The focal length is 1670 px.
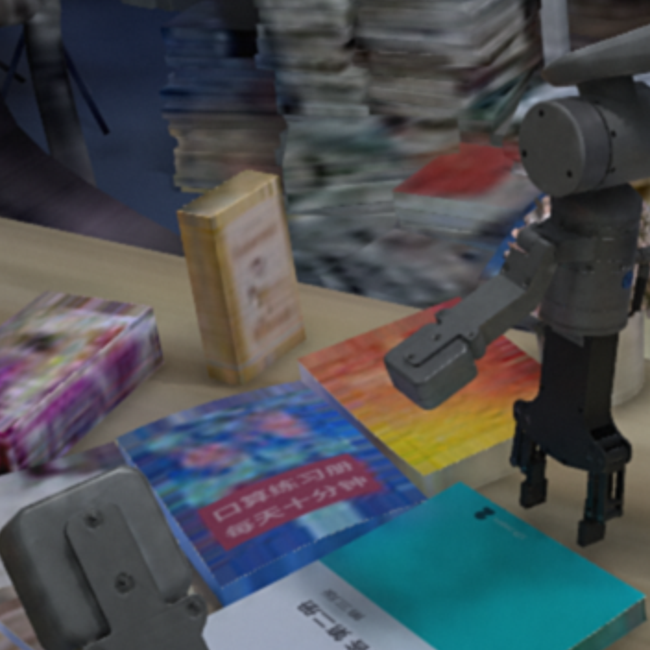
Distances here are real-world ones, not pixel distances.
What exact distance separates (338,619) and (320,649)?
29mm

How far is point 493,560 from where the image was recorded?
3.610ft

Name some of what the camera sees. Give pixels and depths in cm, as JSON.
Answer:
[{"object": "tan upright block", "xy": [233, 283], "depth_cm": 135.4}, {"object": "small patterned box", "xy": [71, 379], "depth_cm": 132.8}]

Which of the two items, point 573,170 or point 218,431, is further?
point 218,431

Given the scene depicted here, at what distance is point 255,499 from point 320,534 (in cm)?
6.5

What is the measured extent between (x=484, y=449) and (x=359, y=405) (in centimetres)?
13.2

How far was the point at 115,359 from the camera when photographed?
1378 millimetres

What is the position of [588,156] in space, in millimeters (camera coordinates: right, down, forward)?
(154, -99, 968)

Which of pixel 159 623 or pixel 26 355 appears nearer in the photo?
pixel 159 623

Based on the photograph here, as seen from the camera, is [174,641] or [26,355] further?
[26,355]

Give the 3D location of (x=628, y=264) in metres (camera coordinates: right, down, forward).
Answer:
(0.188, -0.037, 1.027)

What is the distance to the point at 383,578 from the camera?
110.0 centimetres

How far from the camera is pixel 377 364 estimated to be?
4.400 ft

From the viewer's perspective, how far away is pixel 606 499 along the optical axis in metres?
1.072

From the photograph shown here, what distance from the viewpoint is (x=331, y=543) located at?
114.7 cm

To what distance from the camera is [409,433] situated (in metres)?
1.244

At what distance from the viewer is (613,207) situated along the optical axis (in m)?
1.009

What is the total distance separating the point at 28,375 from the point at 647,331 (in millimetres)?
841
